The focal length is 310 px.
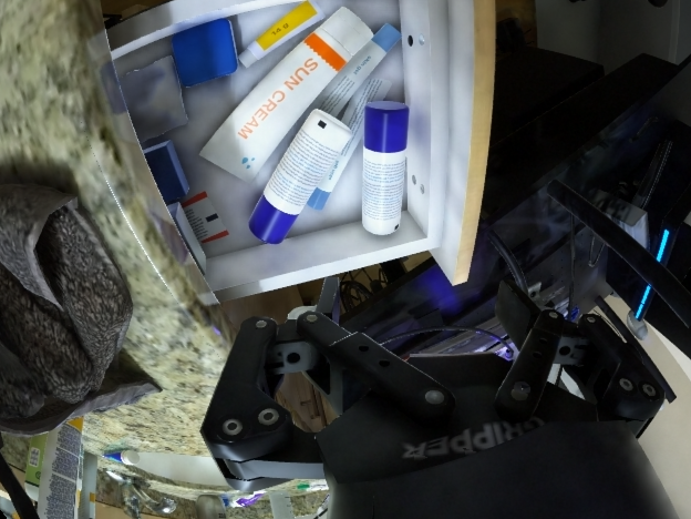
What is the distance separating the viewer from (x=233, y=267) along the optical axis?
0.934 feet

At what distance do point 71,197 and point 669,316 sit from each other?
85.7cm

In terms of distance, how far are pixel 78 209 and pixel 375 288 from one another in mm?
539

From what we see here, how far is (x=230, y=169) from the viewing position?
0.795 ft

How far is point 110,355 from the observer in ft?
0.511

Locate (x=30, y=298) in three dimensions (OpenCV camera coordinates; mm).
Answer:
(-183, 26, 111)

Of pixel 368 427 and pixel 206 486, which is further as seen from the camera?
pixel 206 486

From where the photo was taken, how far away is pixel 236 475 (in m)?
0.065

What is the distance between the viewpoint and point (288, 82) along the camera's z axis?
19.0 centimetres

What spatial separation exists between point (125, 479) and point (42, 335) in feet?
2.112

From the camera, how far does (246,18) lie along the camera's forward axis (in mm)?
169

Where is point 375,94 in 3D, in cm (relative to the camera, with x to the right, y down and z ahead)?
(2.4, -13.7, 23.0)

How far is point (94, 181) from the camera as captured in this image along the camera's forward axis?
0.111 metres

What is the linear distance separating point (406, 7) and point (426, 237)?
0.203 metres

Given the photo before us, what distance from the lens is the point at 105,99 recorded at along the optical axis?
0.099m

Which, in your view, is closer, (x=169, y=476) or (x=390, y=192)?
(x=390, y=192)

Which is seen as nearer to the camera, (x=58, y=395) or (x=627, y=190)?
(x=58, y=395)

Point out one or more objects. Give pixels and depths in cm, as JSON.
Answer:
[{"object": "steel cup", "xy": [208, 511], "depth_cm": 58.2}, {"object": "white cylindrical container", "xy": [316, 148], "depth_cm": 21.7}, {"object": "white bottle", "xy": [380, 219], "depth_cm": 27.3}]
